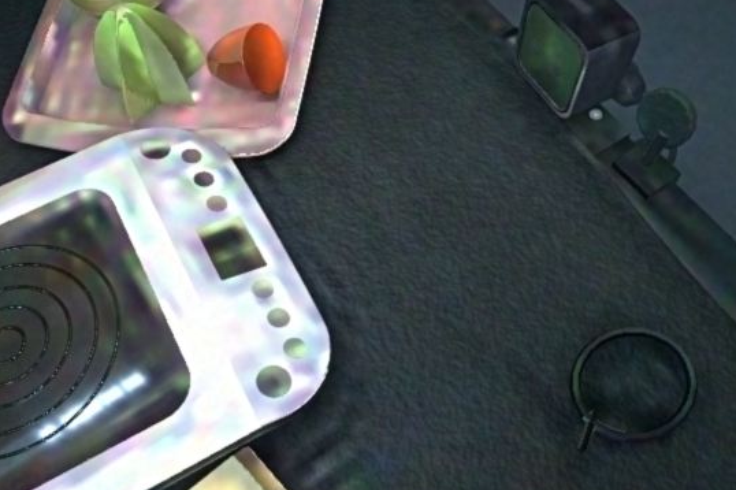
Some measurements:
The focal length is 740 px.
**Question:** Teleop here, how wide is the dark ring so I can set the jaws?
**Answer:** I'd put it at 5.2 centimeters.

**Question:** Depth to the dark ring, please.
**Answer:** I'd estimate 30.7 centimeters.

